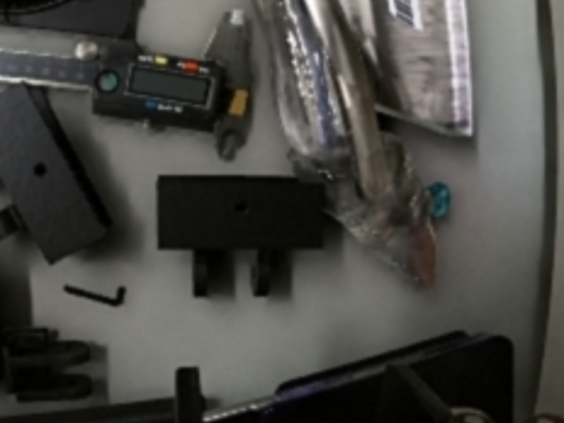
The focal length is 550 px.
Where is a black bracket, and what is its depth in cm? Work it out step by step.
Location: (198, 210)
Endpoints: (158, 237), (322, 237)
Size in the image = 322 - 158 = 164 px
Real size ≈ 7.5 cm
Distance from the camera = focal length · real size / size in the image = 550 · 7.5 / 164 = 25.2 cm
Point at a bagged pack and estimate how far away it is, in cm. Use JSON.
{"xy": [348, 42], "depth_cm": 20.9}
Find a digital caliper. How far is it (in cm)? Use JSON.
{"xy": [125, 66], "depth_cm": 24.0}
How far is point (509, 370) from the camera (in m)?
0.28
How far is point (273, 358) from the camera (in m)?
0.30
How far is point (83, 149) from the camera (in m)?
0.26
